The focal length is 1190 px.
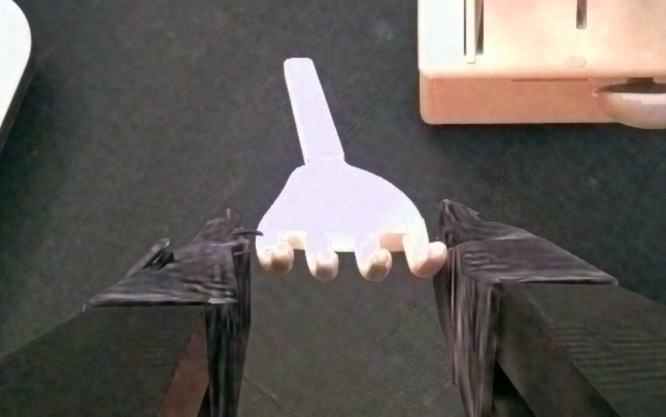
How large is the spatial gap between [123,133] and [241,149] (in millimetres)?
40

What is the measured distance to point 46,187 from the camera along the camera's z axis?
386mm

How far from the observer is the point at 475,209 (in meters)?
0.372

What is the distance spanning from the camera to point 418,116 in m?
0.381

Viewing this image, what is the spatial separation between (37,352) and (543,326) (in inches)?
1.76

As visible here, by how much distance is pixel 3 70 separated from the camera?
362 millimetres

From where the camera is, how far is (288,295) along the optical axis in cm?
37.1

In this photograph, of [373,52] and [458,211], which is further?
[373,52]

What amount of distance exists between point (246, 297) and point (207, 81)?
0.256m

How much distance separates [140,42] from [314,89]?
196 millimetres

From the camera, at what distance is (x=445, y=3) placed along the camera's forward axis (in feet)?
0.889

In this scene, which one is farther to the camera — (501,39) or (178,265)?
(501,39)

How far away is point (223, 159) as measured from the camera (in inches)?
15.10

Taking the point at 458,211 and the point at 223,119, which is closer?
the point at 458,211

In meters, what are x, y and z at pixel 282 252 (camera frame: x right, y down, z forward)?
(-0.005, 0.005, 0.131)

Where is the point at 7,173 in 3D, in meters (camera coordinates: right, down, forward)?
(-0.106, -0.011, 0.389)

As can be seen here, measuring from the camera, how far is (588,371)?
0.313ft

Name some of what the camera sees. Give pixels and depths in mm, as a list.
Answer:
- toy fork [305,219]: 159 mm
- toy spoon [643,100]: 273 mm
